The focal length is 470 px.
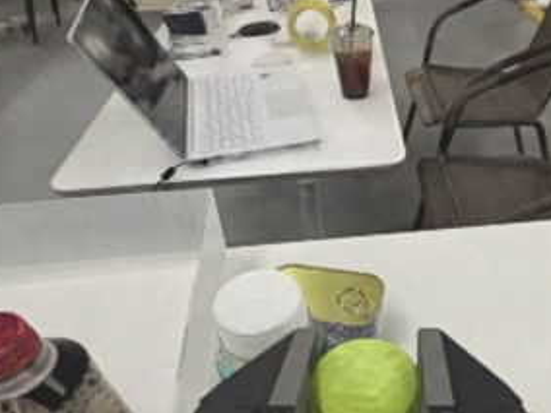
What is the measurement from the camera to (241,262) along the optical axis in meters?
0.51

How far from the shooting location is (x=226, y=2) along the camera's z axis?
1561 mm

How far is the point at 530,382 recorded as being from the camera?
325mm

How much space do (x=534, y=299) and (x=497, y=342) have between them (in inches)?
2.57

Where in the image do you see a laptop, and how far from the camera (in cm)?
(216, 109), 101.8 cm

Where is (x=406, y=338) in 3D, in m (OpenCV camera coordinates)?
(0.114, 0.115, 0.386)

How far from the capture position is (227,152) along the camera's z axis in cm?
88.0

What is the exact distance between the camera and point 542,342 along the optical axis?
0.35m

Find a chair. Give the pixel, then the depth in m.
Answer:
[503, 185], 1.155 m

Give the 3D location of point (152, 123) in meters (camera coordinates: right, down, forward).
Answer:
(-0.178, -0.123, 0.840)

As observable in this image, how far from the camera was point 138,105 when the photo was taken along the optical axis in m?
0.83

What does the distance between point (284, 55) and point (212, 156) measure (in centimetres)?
43.3

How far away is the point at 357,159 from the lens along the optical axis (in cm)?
82.6

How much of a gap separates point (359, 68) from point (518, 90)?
926 millimetres

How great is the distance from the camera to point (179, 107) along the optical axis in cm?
99.9
